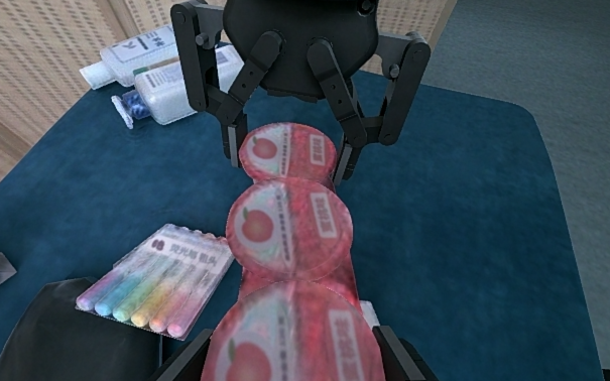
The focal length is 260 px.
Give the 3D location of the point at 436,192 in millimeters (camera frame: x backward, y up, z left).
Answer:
(-350, -3, -171)

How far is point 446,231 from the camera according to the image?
1.057 ft

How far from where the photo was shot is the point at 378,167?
1.203 ft

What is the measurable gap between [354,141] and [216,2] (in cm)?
96.3

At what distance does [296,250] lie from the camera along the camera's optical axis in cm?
14.2

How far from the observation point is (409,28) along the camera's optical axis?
89.5cm

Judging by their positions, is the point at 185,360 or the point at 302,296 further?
the point at 302,296

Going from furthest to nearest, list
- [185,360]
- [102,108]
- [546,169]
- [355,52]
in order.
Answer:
1. [102,108]
2. [546,169]
3. [355,52]
4. [185,360]

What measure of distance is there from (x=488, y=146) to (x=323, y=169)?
0.33m

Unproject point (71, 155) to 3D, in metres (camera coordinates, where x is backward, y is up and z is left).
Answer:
(-0.356, 0.047, 0.321)

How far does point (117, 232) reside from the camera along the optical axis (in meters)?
0.30

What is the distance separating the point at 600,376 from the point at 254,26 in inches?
16.40

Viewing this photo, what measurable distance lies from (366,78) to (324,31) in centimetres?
36.0

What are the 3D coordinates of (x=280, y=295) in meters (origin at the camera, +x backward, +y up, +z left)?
(-0.120, -0.049, 0.011)

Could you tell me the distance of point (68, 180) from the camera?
33.5 cm

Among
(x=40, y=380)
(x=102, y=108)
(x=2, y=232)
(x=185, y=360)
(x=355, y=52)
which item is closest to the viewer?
(x=185, y=360)

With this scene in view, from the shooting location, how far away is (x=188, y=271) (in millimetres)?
248

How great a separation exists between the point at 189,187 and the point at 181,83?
5.70 inches

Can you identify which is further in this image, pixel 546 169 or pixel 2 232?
pixel 546 169

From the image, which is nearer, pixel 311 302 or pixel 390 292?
pixel 311 302

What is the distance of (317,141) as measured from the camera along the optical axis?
0.692ft

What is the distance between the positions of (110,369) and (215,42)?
0.796 feet

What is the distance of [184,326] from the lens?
20.1 cm
